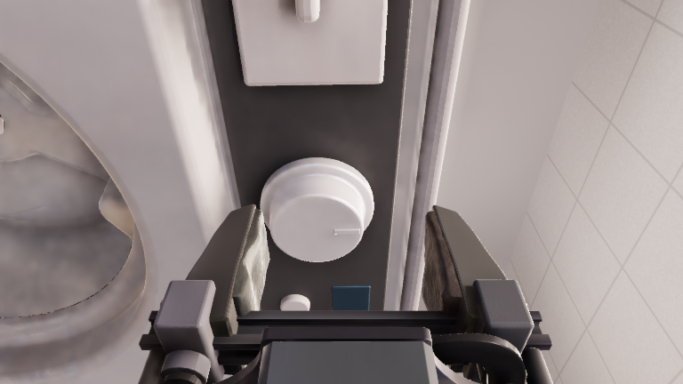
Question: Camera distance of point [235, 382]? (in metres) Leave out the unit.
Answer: 0.085

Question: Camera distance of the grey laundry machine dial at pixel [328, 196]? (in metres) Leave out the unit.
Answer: 0.176

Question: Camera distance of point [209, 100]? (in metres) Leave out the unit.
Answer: 0.172

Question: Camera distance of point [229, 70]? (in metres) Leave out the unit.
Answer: 0.162

